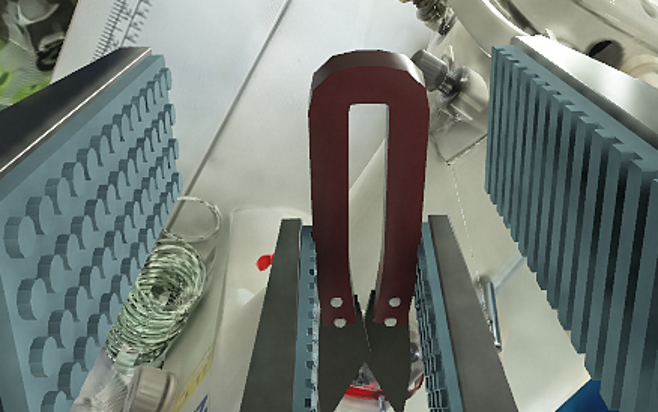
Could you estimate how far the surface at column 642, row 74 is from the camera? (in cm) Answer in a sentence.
The depth is 27.4cm.
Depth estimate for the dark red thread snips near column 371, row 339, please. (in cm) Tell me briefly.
Around 18.8cm.
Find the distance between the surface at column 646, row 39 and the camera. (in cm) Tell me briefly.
Somewhere near 27.5cm.
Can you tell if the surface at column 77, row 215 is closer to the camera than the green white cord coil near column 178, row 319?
yes
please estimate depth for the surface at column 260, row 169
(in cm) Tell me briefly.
About 56.6cm from the camera.
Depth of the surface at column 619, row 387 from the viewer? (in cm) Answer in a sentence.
I'd estimate 6.3cm.
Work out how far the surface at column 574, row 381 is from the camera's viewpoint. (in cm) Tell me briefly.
Close to 71.0cm.
